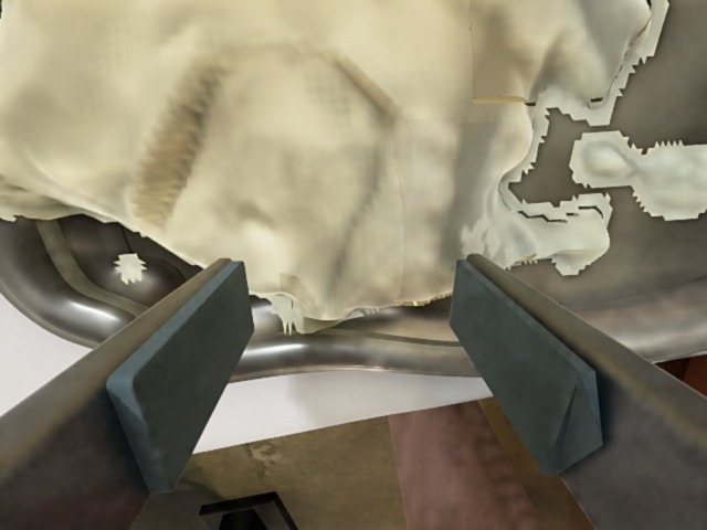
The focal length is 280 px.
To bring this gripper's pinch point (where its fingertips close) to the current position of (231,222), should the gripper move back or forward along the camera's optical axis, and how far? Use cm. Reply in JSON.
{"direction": "forward", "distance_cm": 2.0}

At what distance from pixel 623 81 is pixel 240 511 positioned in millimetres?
1858

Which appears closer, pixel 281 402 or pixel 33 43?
pixel 33 43

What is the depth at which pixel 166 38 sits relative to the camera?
3.01 inches

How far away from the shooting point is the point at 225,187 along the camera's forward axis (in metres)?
0.093

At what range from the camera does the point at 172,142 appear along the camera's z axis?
0.081 metres

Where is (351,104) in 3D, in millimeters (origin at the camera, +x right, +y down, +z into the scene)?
(-1, -48, 85)

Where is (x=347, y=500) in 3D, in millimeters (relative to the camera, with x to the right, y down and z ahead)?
(-30, 1179, 1416)

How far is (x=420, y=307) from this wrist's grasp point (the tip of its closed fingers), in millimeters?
77

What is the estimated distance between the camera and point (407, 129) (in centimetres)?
7.7

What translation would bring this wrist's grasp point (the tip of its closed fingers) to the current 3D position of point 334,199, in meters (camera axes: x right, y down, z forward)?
(-0.006, -0.031, 0.018)

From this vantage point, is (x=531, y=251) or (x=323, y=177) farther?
(x=531, y=251)

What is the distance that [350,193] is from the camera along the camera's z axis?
3.80 inches

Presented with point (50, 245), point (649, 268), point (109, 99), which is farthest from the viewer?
point (649, 268)

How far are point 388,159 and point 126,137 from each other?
73 millimetres

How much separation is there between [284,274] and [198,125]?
0.055 m

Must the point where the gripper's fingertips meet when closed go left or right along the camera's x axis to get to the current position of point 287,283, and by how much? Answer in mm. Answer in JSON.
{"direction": "left", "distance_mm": 25}

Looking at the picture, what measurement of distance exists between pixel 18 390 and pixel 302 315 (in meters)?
0.171

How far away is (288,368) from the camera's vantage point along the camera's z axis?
128 mm

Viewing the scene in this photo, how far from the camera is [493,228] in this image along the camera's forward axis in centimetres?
10.0

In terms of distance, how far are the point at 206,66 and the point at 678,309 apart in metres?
0.231

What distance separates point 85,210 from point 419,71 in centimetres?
13.6

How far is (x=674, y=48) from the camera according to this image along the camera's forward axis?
0.105 m

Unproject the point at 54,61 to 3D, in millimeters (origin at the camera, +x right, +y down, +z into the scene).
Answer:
(-82, -56, 77)

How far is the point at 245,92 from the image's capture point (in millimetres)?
82

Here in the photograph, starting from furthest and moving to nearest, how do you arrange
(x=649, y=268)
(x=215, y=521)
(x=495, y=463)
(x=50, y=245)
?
1. (x=215, y=521)
2. (x=495, y=463)
3. (x=649, y=268)
4. (x=50, y=245)

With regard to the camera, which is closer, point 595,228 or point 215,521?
point 595,228
